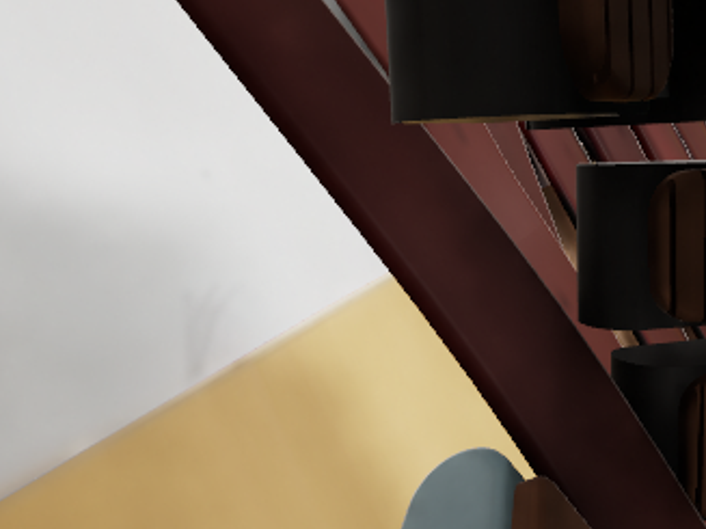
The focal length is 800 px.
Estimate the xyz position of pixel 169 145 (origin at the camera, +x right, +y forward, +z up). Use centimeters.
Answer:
(-3.9, 17.9, 2.6)

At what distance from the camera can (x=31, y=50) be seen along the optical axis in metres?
0.17

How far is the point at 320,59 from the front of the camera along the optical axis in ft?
0.31

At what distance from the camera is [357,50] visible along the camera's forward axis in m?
0.10

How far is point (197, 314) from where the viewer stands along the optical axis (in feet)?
0.57

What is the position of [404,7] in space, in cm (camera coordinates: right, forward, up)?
(0.3, 4.6, 1.5)

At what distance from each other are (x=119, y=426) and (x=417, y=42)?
0.439 feet

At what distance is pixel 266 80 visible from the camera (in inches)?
3.52

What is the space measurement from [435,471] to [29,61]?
13.0 cm

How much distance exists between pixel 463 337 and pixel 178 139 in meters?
0.11

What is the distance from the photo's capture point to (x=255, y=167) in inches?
7.32

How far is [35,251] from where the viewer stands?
16.4cm

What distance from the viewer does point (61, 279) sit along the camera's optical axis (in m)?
0.17

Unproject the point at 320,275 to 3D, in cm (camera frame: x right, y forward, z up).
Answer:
(-0.7, 18.6, -0.2)

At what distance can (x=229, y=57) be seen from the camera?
8.9cm
